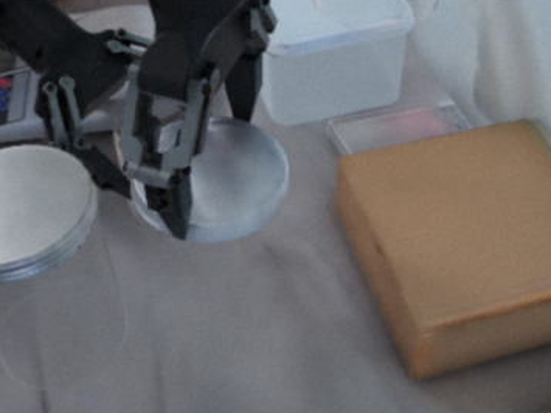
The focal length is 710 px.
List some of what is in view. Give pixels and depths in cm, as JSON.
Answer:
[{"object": "clear jar", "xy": [87, 328], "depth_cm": 43.0}, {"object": "brown cardboard box", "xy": [443, 247], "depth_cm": 47.1}, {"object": "translucent box", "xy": [356, 83], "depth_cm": 60.5}]

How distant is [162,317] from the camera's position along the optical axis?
499mm

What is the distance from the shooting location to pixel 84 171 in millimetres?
400

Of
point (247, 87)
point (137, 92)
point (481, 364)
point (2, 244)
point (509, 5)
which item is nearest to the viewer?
point (137, 92)

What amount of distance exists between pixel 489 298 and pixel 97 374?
0.259 meters

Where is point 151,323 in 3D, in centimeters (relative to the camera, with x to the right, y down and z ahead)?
(-8.7, 8.2, 49.5)

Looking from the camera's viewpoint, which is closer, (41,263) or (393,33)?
(41,263)

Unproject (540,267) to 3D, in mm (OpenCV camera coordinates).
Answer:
(170, 39, 462)

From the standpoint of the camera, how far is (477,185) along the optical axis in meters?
0.508

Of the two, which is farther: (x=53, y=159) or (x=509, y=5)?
(x=509, y=5)

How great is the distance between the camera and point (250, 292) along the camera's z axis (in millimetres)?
513

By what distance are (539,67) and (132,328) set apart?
1.169ft

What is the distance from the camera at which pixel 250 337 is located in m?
0.489

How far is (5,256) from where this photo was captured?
359 mm

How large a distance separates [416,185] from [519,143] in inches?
3.64

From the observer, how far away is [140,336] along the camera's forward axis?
19.23 inches

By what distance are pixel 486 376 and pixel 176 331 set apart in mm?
210

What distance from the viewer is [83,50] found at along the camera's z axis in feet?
1.742
